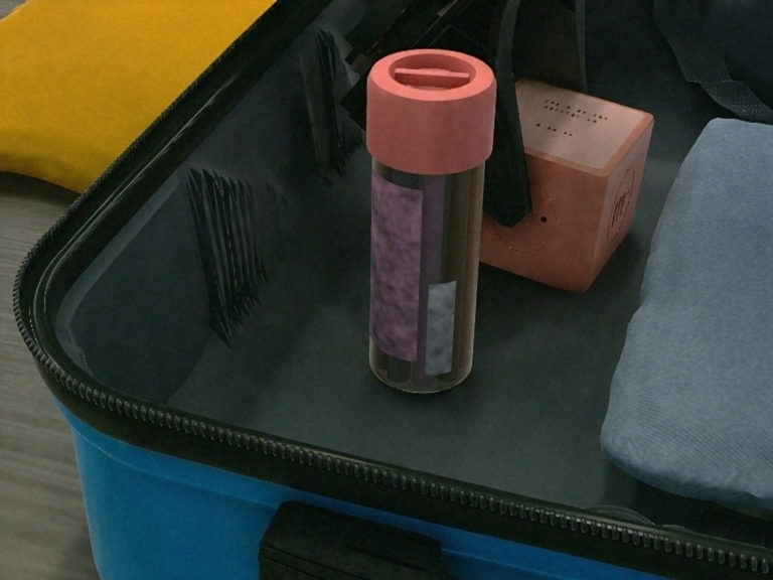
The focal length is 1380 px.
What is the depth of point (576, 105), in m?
0.586
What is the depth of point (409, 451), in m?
0.486
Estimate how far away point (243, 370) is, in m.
0.508
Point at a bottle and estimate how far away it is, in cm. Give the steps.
Position in the image: (431, 345)
Endpoints: (370, 274), (478, 277)
Size in pixels = √((478 − 370)² + (277 − 274)²) = 108 px
Actual size ≈ 3.9 cm
Depth = focal length × actual size ÷ size in pixels = 1380 × 3.9 ÷ 108 = 49.8 cm
